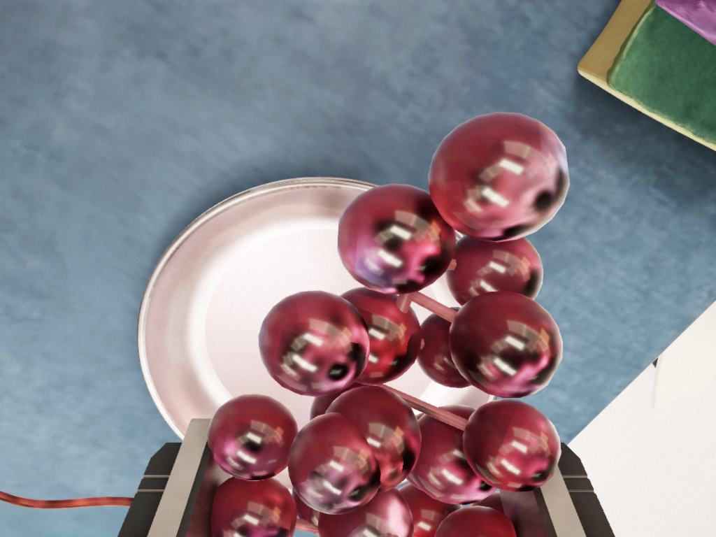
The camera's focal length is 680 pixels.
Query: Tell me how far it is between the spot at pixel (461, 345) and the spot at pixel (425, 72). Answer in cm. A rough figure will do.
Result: 14
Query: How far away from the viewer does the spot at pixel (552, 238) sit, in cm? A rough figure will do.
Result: 25
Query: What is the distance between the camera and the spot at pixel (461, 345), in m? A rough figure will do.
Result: 0.12
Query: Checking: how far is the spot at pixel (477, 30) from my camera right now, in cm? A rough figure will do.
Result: 22
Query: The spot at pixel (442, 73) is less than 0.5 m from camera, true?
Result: Yes.
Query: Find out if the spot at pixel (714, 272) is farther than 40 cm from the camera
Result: No.
